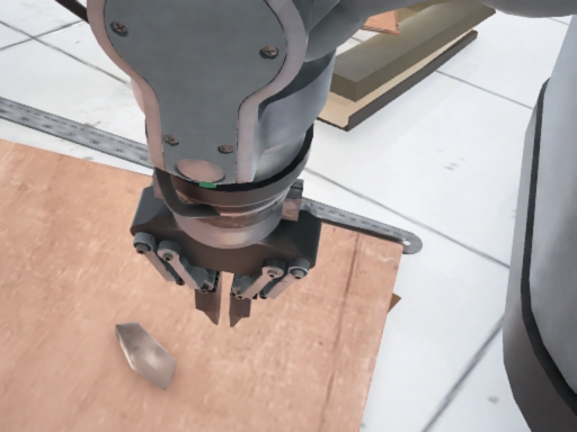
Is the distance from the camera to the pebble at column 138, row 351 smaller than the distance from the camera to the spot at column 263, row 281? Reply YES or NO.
NO
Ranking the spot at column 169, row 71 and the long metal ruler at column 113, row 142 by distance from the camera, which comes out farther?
the long metal ruler at column 113, row 142
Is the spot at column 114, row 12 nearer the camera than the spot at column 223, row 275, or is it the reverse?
the spot at column 114, row 12
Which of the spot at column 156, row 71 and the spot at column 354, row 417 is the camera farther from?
the spot at column 354, row 417
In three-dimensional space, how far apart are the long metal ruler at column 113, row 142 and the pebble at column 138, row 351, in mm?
286 mm
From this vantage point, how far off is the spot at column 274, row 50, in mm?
204 mm
